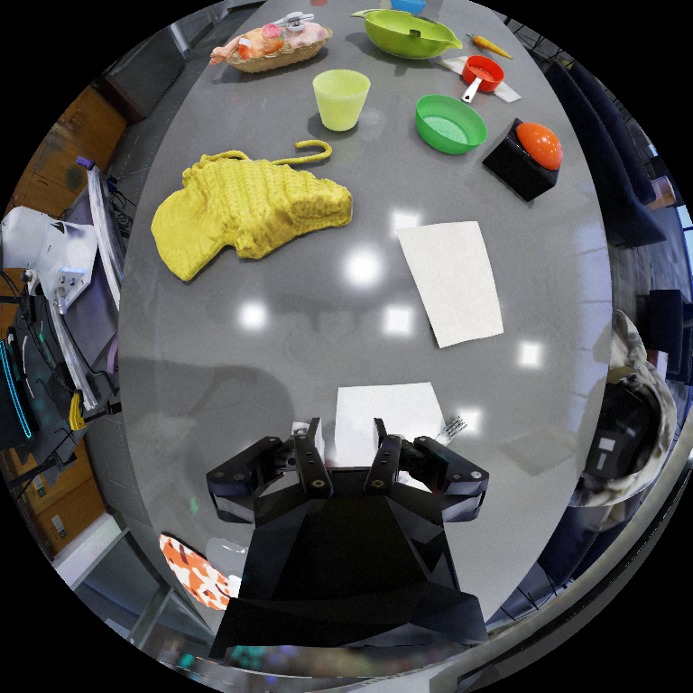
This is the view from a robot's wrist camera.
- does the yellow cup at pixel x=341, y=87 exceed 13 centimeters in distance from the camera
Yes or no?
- yes
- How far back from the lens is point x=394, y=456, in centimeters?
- 11.9 centimeters
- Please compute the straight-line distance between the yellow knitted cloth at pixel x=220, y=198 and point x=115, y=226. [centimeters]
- 41.6 centimeters
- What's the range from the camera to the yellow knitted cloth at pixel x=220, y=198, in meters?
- 0.250 meters
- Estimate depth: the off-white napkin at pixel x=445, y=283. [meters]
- 0.312 meters
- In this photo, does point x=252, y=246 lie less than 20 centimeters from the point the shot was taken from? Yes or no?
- no
